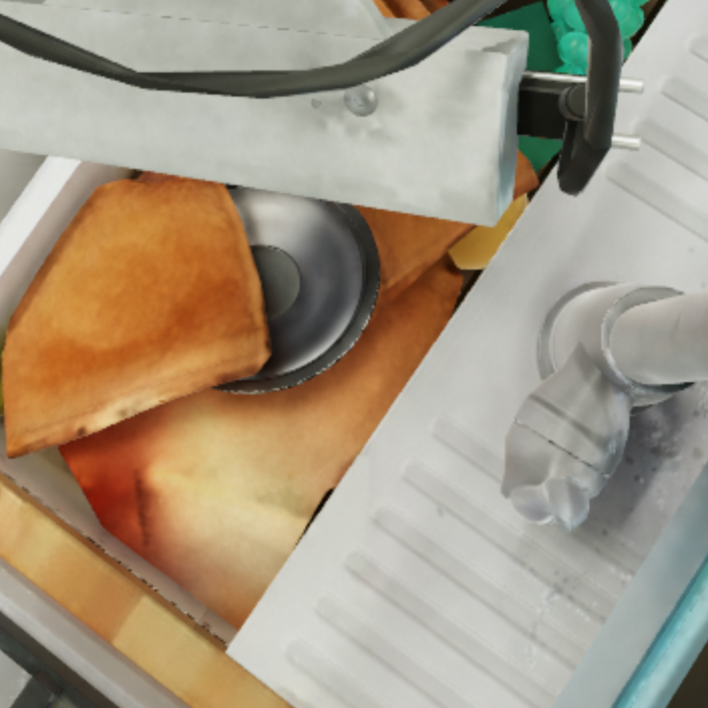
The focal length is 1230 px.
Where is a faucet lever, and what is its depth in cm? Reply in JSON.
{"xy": [556, 447], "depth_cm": 36.2}
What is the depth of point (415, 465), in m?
0.427
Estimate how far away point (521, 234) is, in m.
0.434
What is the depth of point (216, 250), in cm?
47.5
